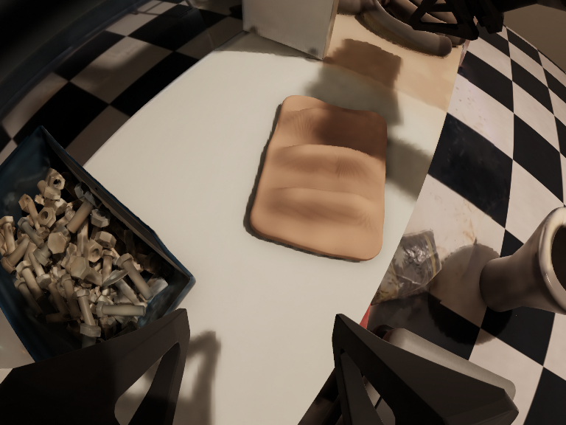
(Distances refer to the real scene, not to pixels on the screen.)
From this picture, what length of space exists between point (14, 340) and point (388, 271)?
817 millimetres

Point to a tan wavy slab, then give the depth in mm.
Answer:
(325, 143), 249 mm

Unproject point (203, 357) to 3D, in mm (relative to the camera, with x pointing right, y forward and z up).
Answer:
(-55, 181, -100)

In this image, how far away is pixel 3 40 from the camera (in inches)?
33.31

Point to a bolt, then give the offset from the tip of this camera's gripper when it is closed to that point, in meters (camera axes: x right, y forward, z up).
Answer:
(26, 223), offset (-0.181, 0.047, 0.037)

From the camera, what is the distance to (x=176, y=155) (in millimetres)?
247

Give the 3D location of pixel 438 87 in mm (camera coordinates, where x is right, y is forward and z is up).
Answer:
(203, 320, 163)

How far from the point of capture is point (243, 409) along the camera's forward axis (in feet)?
0.548

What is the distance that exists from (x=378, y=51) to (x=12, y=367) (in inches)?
19.29

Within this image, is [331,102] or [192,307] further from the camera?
[331,102]

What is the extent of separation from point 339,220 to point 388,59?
0.258 m

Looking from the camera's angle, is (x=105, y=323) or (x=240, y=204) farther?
(x=240, y=204)

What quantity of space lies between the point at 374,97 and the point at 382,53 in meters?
0.101

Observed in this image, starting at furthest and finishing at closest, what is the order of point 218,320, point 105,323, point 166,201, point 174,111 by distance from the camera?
point 174,111 → point 166,201 → point 218,320 → point 105,323

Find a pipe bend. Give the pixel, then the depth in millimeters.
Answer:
[391,31], 342 millimeters

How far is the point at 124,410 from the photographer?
15.6cm

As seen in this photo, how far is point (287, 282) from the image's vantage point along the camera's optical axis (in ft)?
0.680

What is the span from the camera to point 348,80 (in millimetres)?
305

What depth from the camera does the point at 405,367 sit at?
58 millimetres

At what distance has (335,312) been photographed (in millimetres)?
200
